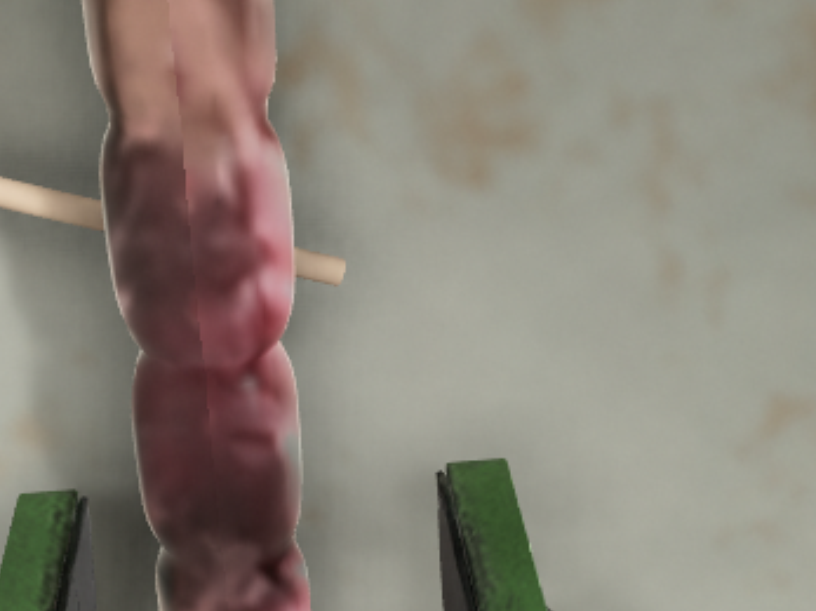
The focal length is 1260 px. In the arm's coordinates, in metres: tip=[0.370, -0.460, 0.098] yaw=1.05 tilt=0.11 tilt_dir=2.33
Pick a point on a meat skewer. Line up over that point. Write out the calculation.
Meat skewer: at (163, 71)
Going straight down, the gripper lands at: (262, 481)
Error right in the picture ≈ -0.007 m
Error up in the picture ≈ 0.059 m
Picture right, in the arm's axes = (cos(yaw), sin(yaw)) = (cos(1.05), sin(1.05)) = (0.498, 0.867)
Picture up, in the arm's axes = (-sin(yaw), cos(yaw)) = (-0.867, 0.498)
Move = error right × picture right + error up × picture up = -0.007 × (0.498, 0.867) + 0.059 × (-0.867, 0.498) = (-0.055, 0.023) m
New position = tip + move = (0.370, -0.460) + (-0.055, 0.023) = (0.315, -0.437) m
Distance to move = √((-0.055)² + 0.023²) = 0.060 m
Lined up to begin with (within 0.02 m)? 0.060 ≥ 0.02, so no
